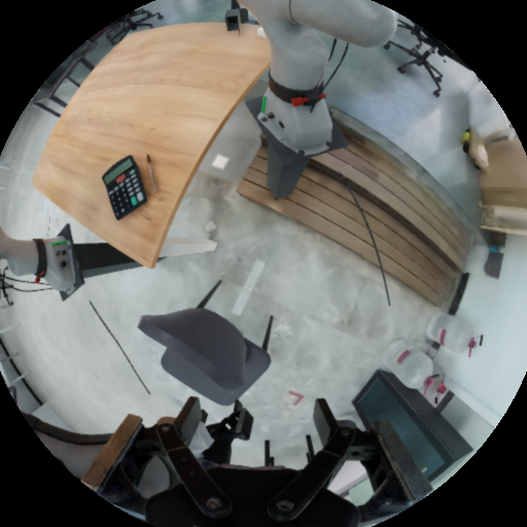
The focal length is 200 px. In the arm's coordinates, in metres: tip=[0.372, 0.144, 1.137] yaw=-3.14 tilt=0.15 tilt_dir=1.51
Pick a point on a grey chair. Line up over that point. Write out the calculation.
Grey chair: at (217, 376)
Going straight down, the gripper lands at: (264, 265)
Gap right in the picture ≈ -0.106 m
Gap up in the picture ≈ -0.180 m
Picture right, in the arm's axes = (cos(yaw), sin(yaw)) = (cos(-3.14), sin(-3.14)) = (-1.000, -0.002)
Picture up, in the arm's axes = (-sin(yaw), cos(yaw)) = (0.002, -1.000)
Move = gap right · picture right + gap up · picture up = -0.106 · (-1.000, -0.002) + (-0.180) · (0.002, -1.000) = (0.106, 0.180) m
New position = tip + move = (0.372, 0.144) + (0.106, 0.180) = (0.478, 0.324) m
Length of the move = √(0.106² + 0.180²) = 0.209 m
Lined up before moving (within 0.02 m)? 0.209 ≥ 0.02, so no
